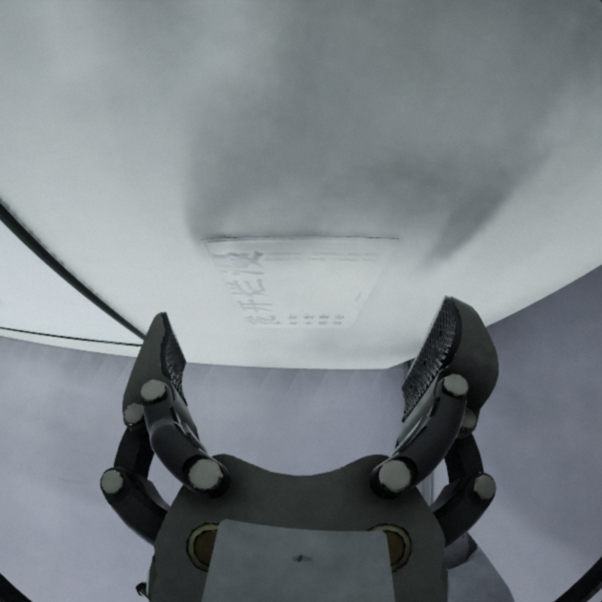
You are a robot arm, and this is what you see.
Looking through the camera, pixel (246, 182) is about 0.100 m away.
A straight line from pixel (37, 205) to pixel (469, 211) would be 0.198 m long.
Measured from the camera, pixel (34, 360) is 0.390 m away.
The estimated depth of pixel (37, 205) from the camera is 0.094 m.
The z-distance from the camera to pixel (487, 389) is 0.077 m.
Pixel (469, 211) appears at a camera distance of 0.110 m.
